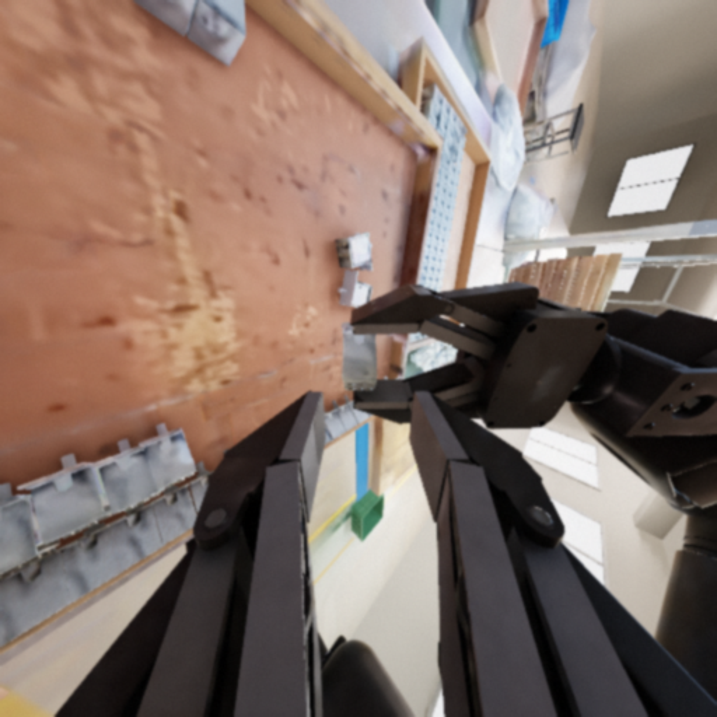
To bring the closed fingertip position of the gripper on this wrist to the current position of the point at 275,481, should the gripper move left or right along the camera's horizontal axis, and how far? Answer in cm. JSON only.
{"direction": "left", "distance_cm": 2.5}

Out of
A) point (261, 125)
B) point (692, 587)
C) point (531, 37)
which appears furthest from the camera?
point (531, 37)

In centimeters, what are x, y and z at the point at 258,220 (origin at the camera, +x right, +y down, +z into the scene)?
(-8.5, -11.7, 18.1)

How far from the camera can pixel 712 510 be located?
0.265m

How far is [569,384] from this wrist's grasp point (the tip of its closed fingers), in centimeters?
12.3

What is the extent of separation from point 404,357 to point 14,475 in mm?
390

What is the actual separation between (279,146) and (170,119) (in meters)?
0.073

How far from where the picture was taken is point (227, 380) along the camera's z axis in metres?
0.202

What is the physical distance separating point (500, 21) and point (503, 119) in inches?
14.19

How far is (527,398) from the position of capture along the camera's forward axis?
0.130 m

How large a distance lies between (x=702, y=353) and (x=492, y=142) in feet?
2.802

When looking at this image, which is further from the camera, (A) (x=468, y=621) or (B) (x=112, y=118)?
(B) (x=112, y=118)

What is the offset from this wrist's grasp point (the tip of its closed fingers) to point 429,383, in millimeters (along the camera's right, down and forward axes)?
(47, -8, 58)

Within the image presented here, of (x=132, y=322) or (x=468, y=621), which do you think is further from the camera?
(x=132, y=322)

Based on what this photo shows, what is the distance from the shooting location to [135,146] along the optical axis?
12.5 centimetres

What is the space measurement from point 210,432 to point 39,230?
17.0 centimetres

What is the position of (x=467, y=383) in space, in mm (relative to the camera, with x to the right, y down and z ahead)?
(72, 16, 142)

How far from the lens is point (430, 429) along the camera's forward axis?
0.071 metres

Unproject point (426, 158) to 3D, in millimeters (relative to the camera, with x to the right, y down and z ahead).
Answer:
(91, -267, 284)

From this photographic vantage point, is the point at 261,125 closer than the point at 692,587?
Yes

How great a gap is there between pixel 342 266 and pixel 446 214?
40.9 centimetres

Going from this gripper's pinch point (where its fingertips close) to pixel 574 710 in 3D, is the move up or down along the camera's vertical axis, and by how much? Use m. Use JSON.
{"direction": "down", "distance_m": 0.019}

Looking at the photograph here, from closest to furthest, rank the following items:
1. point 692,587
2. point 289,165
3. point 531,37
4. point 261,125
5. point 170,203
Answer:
point 170,203
point 261,125
point 289,165
point 692,587
point 531,37

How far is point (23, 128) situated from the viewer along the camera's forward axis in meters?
0.101

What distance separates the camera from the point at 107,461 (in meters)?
0.137

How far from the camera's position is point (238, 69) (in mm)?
146

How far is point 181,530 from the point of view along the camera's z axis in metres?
0.170
